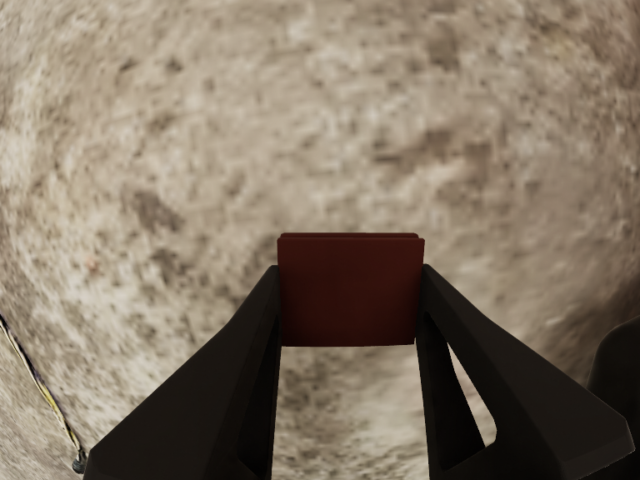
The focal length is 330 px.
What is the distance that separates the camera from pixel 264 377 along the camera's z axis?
3.44 inches

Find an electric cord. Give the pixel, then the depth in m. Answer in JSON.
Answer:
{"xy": [81, 465], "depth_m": 0.221}

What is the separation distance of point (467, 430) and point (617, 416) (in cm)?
5.1

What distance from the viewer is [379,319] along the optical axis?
0.102m

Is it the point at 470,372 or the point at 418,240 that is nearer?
the point at 470,372

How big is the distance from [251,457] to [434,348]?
61mm

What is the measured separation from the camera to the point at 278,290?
96 mm

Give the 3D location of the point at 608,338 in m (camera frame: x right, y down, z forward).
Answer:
(0.154, 0.053, 0.125)

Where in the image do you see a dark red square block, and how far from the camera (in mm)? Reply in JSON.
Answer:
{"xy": [383, 280], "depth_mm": 99}

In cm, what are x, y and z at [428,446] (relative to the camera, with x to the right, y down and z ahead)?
(3.3, 6.2, 8.4)

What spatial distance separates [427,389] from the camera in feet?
0.292

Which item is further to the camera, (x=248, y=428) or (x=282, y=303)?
(x=282, y=303)

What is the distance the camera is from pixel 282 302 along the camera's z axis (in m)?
0.101

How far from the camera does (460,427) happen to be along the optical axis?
79 millimetres

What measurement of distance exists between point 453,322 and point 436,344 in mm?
22

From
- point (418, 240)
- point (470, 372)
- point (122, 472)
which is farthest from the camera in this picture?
point (418, 240)

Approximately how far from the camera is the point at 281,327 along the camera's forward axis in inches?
3.96

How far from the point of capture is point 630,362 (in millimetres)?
103
